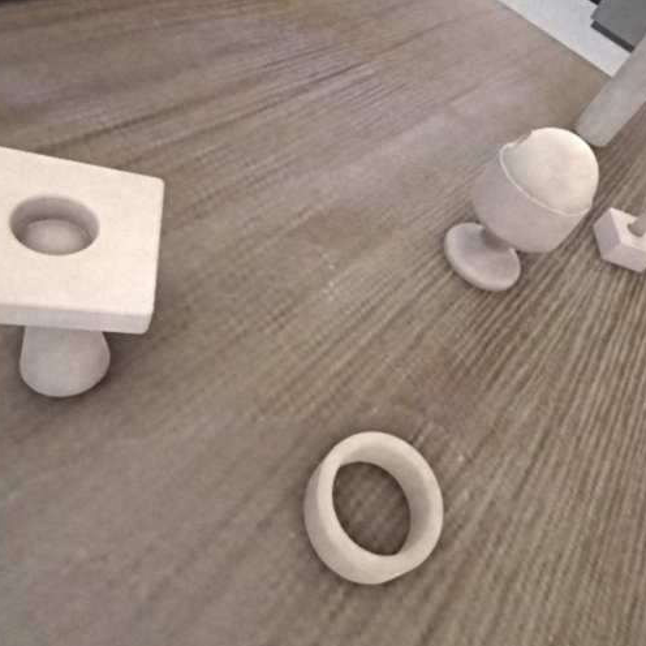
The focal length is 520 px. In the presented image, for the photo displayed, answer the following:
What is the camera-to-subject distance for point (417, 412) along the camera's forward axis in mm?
204

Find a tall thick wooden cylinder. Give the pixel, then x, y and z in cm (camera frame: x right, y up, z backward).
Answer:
(645,56), at (21.8, 18.0, -32.4)

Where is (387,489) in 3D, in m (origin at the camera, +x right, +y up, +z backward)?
(0.022, -0.056, -0.184)

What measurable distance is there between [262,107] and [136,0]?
0.352 feet

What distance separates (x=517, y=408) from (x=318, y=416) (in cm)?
8.8

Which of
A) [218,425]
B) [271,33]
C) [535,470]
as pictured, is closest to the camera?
[218,425]

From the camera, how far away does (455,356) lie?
22.5 centimetres

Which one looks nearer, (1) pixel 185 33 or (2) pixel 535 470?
(2) pixel 535 470

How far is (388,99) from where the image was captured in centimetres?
32.5

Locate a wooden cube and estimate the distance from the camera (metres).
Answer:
(619, 240), 0.285 metres

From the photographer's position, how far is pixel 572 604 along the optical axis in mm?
181

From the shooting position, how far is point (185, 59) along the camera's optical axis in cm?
28.3

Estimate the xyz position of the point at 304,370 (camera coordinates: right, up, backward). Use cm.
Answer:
(-0.7, -1.7, -19.9)

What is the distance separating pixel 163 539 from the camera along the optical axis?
15.7cm

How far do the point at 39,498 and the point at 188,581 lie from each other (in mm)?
46

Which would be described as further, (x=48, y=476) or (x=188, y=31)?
(x=188, y=31)

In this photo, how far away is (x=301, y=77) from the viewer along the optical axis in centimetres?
30.8

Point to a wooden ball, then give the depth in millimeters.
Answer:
(560,153), 199 millimeters

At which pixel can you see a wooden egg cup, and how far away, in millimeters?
[539, 224], 211 millimeters

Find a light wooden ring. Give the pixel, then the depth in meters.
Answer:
[427, 486], 0.171 meters

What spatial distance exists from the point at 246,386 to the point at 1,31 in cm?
21.5

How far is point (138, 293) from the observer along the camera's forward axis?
0.401 ft
